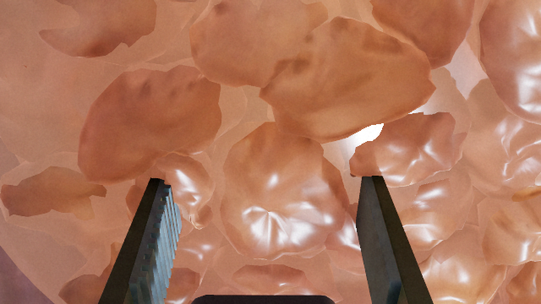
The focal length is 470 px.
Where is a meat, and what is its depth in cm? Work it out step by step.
Position in the image: (229, 31)
Opposite edges: (258, 9), (258, 87)
Span in pixels = 87 − 9 = 78 px
Actual span ≈ 2.2 cm
Depth = focal length × actual span / span in pixels = 470 × 2.2 / 78 = 13.3 cm
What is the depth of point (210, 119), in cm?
14.8
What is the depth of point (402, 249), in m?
0.130
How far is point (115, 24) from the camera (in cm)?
13.1
